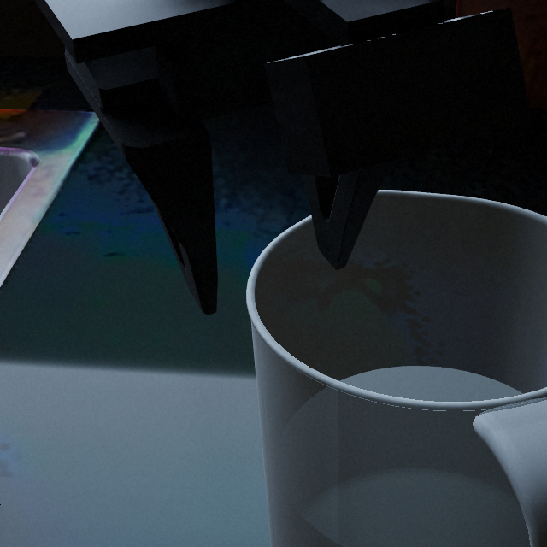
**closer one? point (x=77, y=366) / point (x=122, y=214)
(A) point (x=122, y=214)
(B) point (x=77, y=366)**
(B)

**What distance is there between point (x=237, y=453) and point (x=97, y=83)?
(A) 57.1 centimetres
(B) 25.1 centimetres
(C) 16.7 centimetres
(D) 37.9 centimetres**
(B)

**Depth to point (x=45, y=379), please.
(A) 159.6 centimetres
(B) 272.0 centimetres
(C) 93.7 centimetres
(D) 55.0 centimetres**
(D)

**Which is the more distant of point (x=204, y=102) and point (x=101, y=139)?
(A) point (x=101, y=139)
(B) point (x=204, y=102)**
(A)

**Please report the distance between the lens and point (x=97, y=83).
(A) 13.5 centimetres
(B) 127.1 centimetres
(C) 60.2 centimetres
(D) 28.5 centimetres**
(D)

